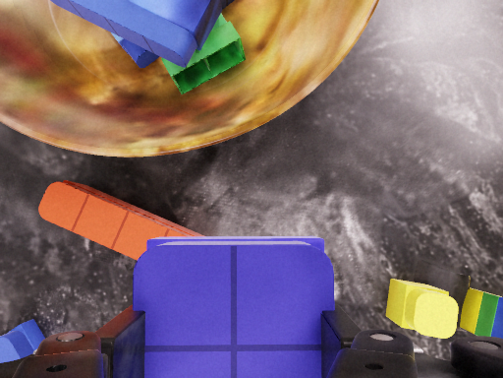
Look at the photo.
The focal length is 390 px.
Gripper-to-green toy brick @ (217, 54) alignment offset, please. Give it in millimeters.
Answer: 24 mm to the left, then 179 mm up
Lateral offset direction of the yellow toy brick @ (473, 313) relative to the TCP: left or right?
Answer: right
Is the small yellow toy brick @ (420, 307) positioned to the left or right of the gripper in this frame?
Answer: right
Along the approach vector, what's the offset from the TCP to the small yellow toy brick @ (420, 307), in millimeters?
Answer: 139 mm
Would a 90 mm advance of the TCP along its approach vector fall short of the yellow toy brick @ (473, 313)?
Answer: yep
